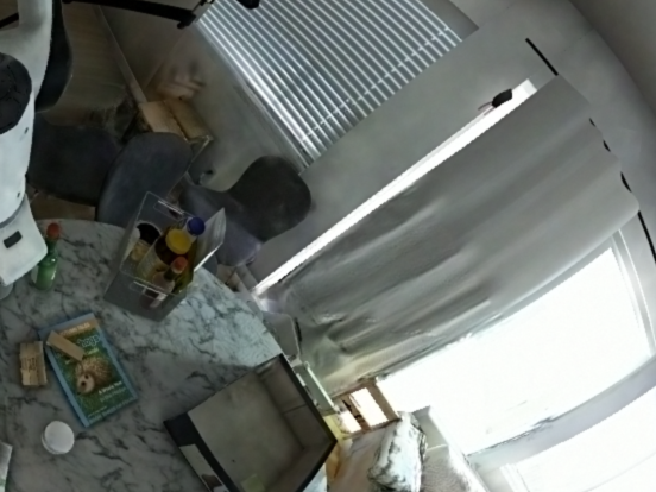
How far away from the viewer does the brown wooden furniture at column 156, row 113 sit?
174.6 cm
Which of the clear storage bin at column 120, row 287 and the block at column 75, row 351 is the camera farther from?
the clear storage bin
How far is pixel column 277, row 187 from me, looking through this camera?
163.0 cm
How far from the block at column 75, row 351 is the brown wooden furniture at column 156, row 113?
181.7 cm
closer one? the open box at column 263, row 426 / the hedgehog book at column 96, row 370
the hedgehog book
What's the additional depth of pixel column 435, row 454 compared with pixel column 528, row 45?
23.3 cm
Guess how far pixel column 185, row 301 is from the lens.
73.1 cm
